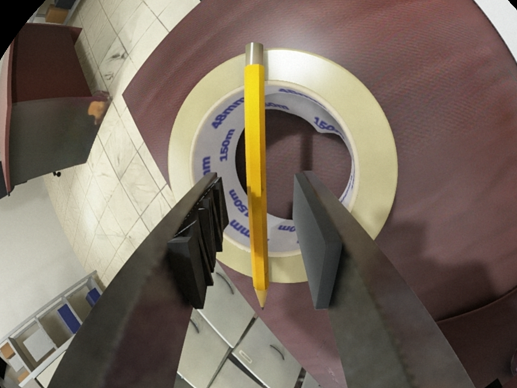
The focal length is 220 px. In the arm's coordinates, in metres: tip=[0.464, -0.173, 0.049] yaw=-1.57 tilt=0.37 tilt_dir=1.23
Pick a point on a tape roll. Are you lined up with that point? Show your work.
Tape roll: at (334, 101)
Where the gripper would land: (293, 173)
Offset right in the picture ≈ 0.026 m
Offset up in the picture ≈ 0.038 m
Picture right, in the arm's axes = (cos(yaw), sin(yaw)) = (cos(-1.57), sin(-1.57)) = (0.001, -1.000)
Picture up, in the arm's axes = (-sin(yaw), cos(yaw)) = (1.000, 0.001)
Move = offset right × picture right + offset up × picture up = 0.026 × (0.001, -1.000) + 0.038 × (1.000, 0.001) = (0.038, -0.026) m
Goal = tip + move = (0.464, -0.173) + (0.038, -0.026) = (0.502, -0.199) m
Distance to move = √(0.038² + (-0.026)²) = 0.046 m
Lined up (within 0.02 m)? 0.046 ≥ 0.02, so no
